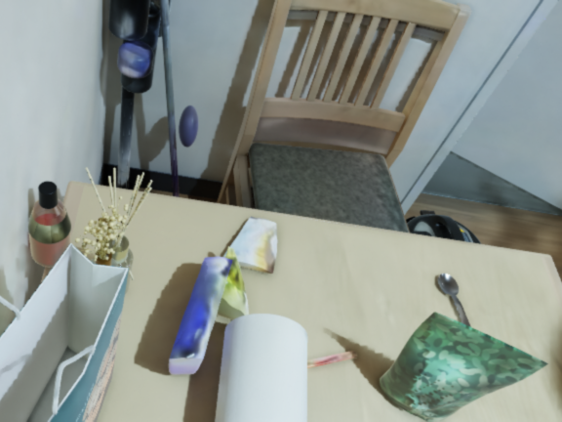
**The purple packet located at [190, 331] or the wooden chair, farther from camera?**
The wooden chair

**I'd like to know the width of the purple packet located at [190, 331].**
4.0 cm

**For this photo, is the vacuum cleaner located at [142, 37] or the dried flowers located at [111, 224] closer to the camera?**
The dried flowers

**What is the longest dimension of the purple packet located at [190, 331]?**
17.3 cm

